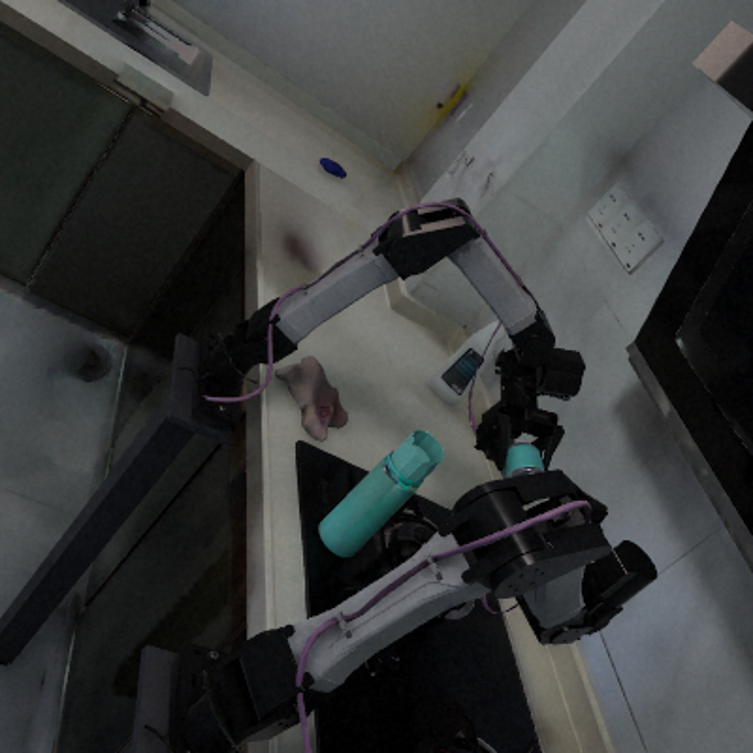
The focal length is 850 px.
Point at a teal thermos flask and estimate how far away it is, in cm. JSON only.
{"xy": [356, 529], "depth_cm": 123.8}
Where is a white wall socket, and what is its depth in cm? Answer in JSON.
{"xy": [618, 204], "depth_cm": 185.5}
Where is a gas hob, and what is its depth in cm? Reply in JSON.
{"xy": [401, 541], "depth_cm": 129.8}
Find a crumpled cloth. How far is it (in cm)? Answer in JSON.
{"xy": [313, 394], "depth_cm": 152.3}
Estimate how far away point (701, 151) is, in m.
1.725
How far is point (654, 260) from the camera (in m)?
1.699
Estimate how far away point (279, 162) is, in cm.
231.2
